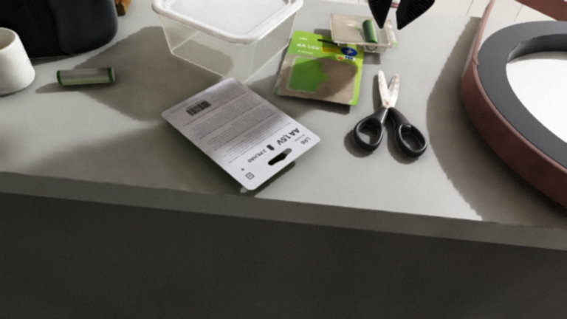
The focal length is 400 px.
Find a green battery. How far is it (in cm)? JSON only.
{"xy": [367, 26], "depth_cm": 47.9}
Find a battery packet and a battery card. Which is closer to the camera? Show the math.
Battery packet: pixel (256, 128), depth ≈ 34.3 cm
Battery card: pixel (310, 57), depth ≈ 44.0 cm
Depths: 34.3 < 44.0
Closer to the camera: battery packet
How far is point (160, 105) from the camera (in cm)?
37.8
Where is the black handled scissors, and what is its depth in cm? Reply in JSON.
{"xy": [390, 95], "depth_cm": 41.0}
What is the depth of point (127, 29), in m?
0.46
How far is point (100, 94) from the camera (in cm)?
38.2
